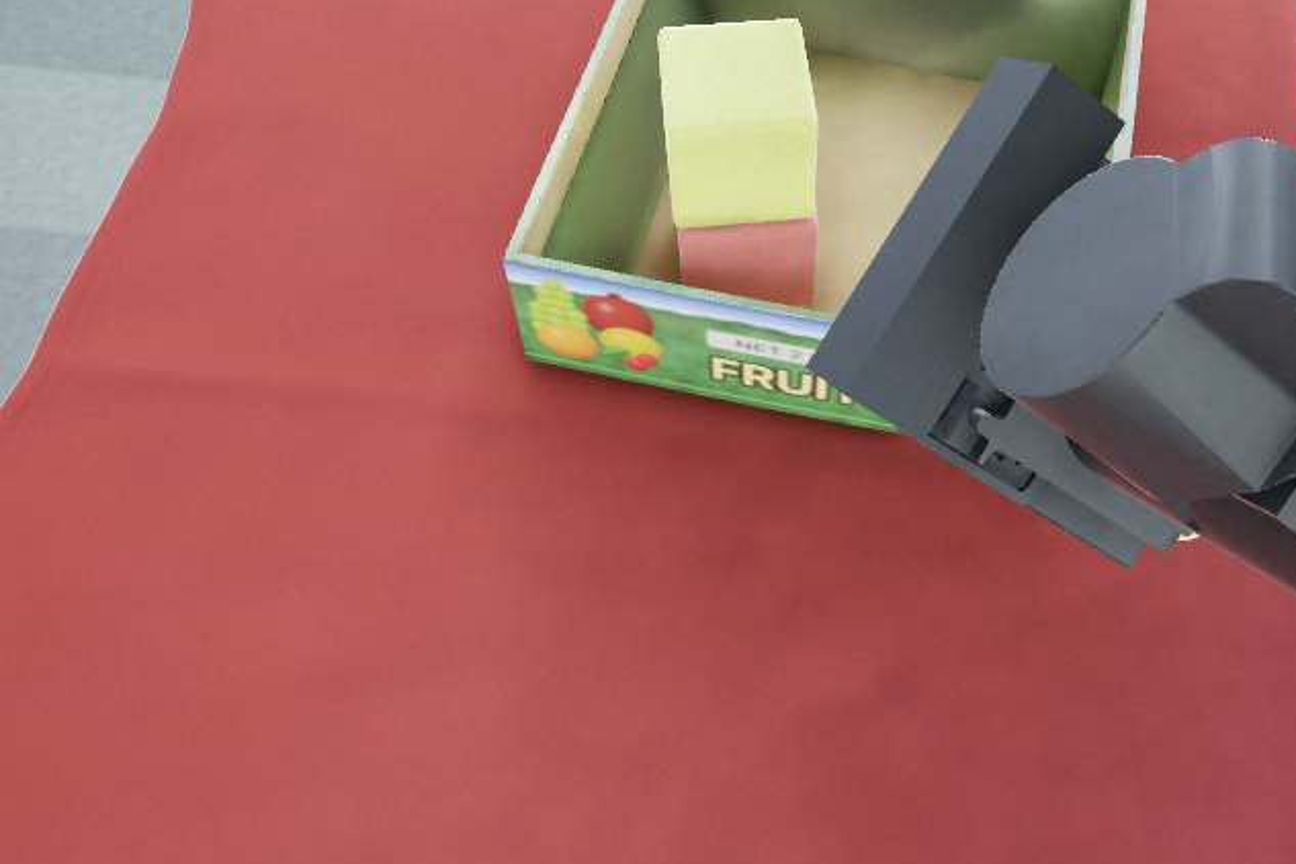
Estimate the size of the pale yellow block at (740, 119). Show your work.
True size ~ 8.3 cm
Edge pixels: (733, 22), (748, 223)
Size in pixels = sqrt((748 - 733)**2 + (223 - 22)**2) = 202 px
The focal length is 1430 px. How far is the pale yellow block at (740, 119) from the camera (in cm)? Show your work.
Depth = focal length * true size / size in pixels = 1430 * 8.3 / 202 = 58.8 cm
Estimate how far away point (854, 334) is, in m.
0.34
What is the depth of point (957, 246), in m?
0.33
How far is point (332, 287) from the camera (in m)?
0.67
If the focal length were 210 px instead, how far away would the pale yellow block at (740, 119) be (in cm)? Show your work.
Depth = focal length * true size / size in pixels = 210 * 8.3 / 202 = 8.6 cm
